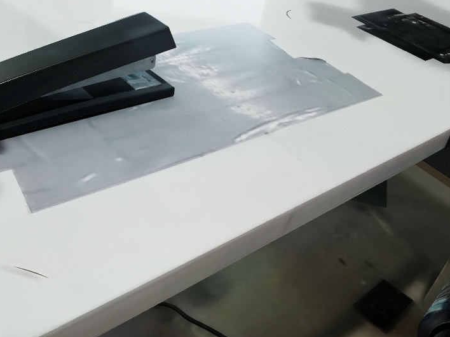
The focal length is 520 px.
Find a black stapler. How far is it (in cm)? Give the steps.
Location: (75, 92)
Edges: (49, 43), (69, 122)
Size in the image = √((69 − 49)² + (122 − 43)²) = 81 px
True size ≈ 5.6 cm
Distance = focal length × true size ÷ size in the image = 520 × 5.6 ÷ 81 = 36.0 cm
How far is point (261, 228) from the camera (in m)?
0.330
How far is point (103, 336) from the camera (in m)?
1.074
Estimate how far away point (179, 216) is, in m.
0.319
